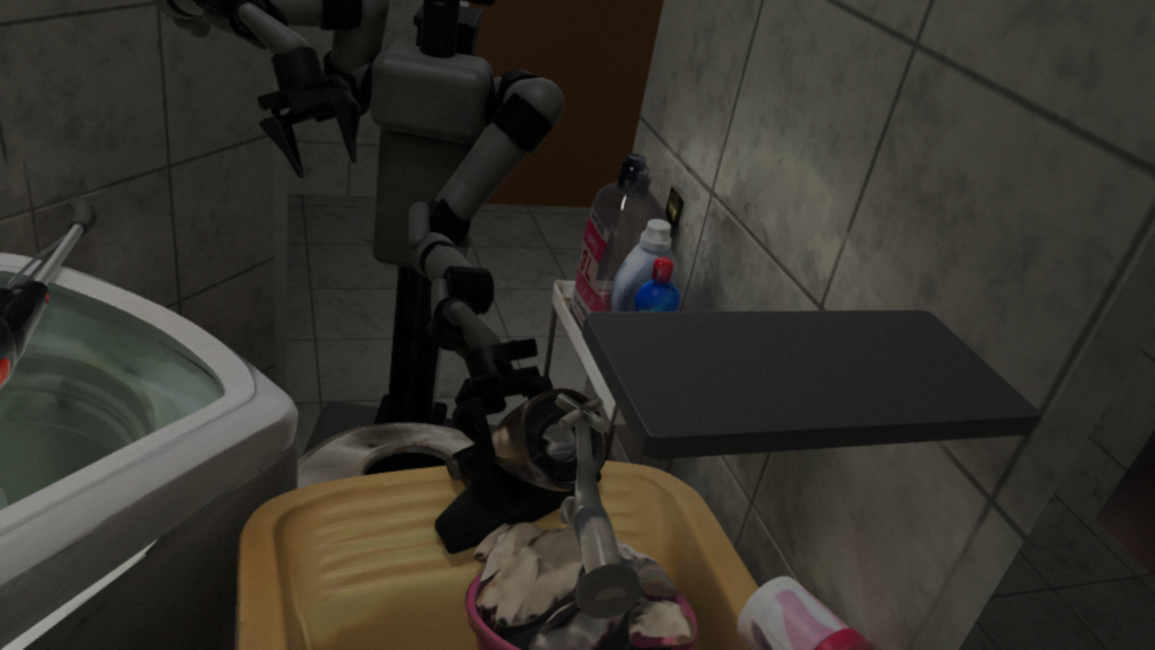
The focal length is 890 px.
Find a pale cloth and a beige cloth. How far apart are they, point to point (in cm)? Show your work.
Pale cloth: at (658, 626), depth: about 97.2 cm
Beige cloth: at (522, 570), depth: about 101.5 cm
Difference in the image plane: about 15.8 cm
Depth difference = 101.5 - 97.2 = 4.3 cm
Total distance = sqrt(difference in the image plane^2 + depth difference^2) = sqrt(15.8^2 + 4.3^2) = 16.4 cm
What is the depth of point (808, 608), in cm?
95.0
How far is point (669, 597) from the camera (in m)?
1.076
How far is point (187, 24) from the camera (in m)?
1.269
